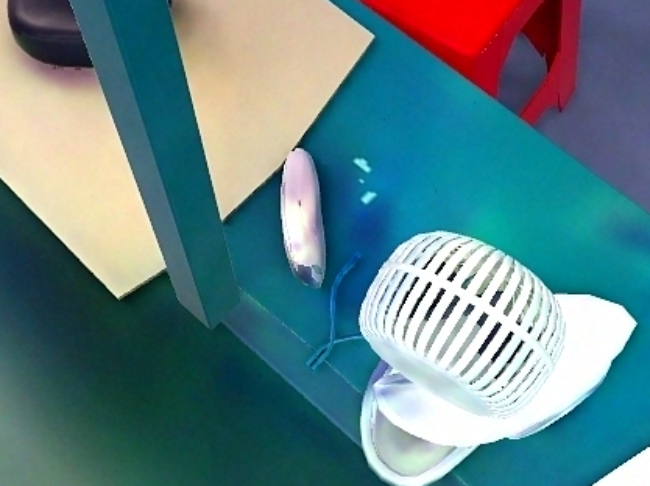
nearer of the point at 614,130 and the point at 201,346 - the point at 201,346
the point at 211,387 z-depth - 1.022 meters
depth at the point at 31,49 - 1.143 meters
